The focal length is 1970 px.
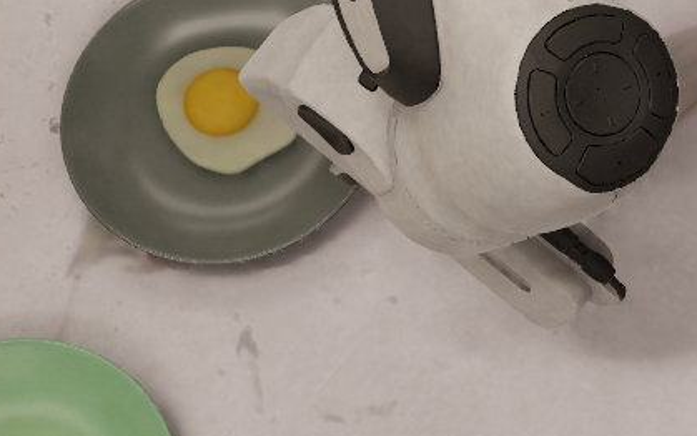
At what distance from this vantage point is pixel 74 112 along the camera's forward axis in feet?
3.62

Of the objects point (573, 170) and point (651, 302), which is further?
point (651, 302)

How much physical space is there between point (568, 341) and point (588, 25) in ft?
1.08

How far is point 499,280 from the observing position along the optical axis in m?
0.96

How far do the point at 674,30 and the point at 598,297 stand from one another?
23.1cm

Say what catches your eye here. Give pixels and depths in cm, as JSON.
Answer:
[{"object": "grey plate", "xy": [127, 180], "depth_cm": 109.6}]

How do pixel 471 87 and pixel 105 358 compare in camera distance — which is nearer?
pixel 471 87

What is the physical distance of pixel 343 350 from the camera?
1052 mm

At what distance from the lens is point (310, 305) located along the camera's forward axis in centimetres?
106.4

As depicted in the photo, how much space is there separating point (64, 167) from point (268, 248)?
137mm

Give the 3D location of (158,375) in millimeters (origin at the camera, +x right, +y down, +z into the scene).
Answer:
(-101, 84, 1058)

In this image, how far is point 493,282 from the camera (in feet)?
3.17

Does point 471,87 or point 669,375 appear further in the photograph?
point 669,375

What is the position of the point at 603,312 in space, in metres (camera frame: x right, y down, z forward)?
(0.135, 0.050, 1.043)

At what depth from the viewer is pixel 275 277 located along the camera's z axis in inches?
42.23

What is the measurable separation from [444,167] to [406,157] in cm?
4.8

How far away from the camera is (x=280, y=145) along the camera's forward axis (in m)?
1.09

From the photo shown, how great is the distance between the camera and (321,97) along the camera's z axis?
0.87m
